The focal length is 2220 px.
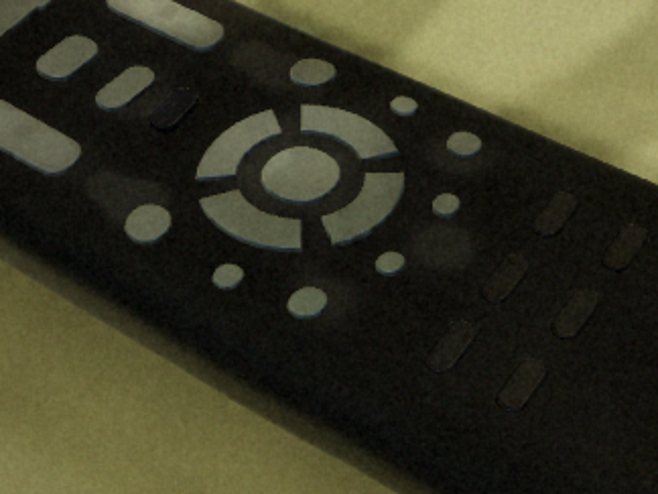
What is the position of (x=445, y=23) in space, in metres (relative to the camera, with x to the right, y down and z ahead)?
(0.018, -0.035, 0.348)

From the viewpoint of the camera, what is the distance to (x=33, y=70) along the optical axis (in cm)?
29.9

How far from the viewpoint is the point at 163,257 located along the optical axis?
0.908 feet

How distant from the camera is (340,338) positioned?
0.267 meters

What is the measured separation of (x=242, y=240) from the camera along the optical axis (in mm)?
277

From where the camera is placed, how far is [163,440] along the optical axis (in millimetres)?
293

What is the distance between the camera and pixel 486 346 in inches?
10.46

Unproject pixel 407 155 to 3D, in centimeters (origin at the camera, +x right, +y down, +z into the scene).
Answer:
(1.0, -1.2, 28.9)

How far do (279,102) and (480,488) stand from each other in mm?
66

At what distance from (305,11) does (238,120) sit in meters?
0.062

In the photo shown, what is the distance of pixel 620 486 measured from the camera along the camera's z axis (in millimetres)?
253

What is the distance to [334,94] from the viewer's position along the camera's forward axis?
11.69 inches

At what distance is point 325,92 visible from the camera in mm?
297

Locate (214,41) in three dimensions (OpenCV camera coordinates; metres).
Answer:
(-0.016, -0.028, 0.302)
